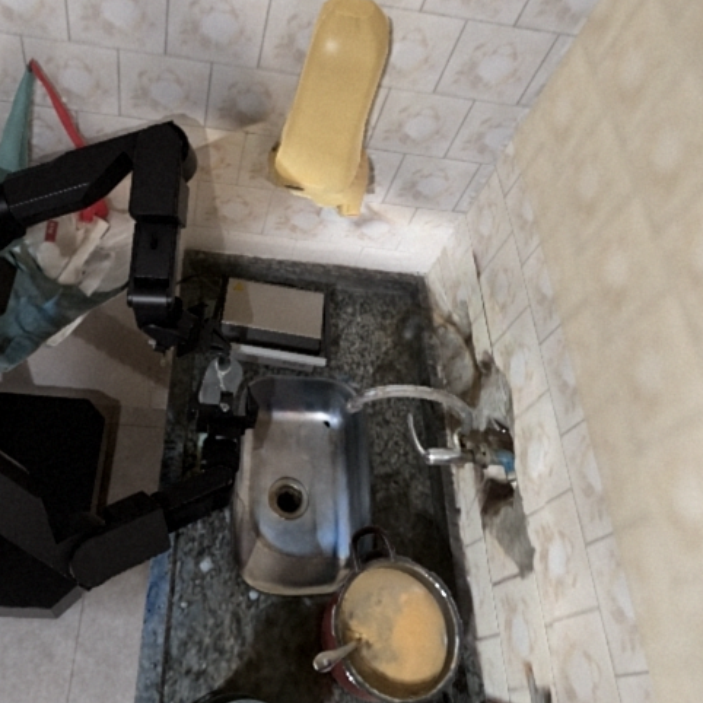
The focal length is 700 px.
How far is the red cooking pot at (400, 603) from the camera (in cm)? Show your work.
Actual span ≈ 24.8 cm
Opposite edges: (353, 695), (447, 588)
Apparent span = √((447 - 353)² + (695 - 588)²) = 142 px
Depth = focal length × actual span / apparent span = 700 × 24.8 / 142 = 122.3 cm
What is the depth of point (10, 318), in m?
1.512
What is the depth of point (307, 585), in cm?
150.6
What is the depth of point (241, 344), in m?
1.523
